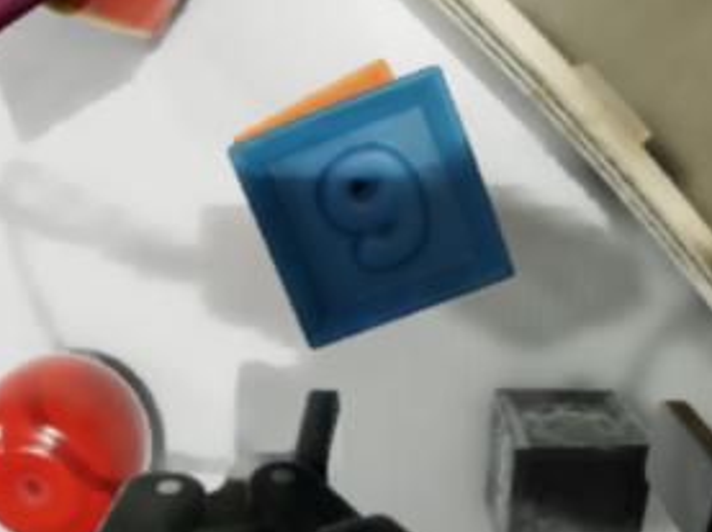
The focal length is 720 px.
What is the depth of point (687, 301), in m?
0.280
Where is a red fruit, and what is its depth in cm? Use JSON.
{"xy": [73, 427], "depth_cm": 23.6}
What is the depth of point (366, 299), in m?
0.176
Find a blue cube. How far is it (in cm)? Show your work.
Pixel: (353, 248)
Edges: (267, 249), (477, 168)
Size in the image = sqrt((477 - 267)^2 + (249 - 168)^2) = 225 px
Real size ≈ 5.3 cm
Depth = focal length * real size / size in the image = 720 * 5.3 / 225 = 17.0 cm
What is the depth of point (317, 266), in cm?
17.4
